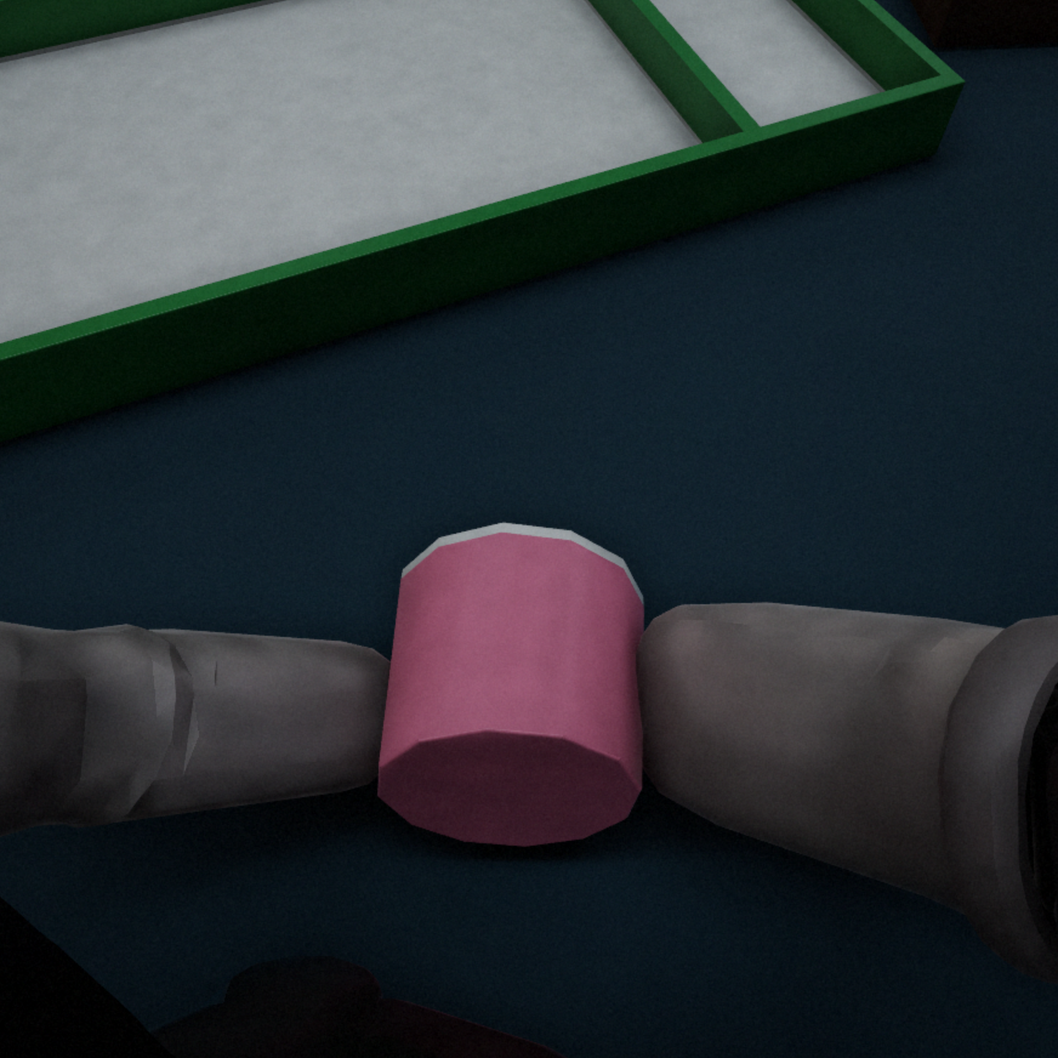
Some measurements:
Am I right that the pink cylinder located at x=466, y=734 is wider than 4 centimetres? True or false?
False
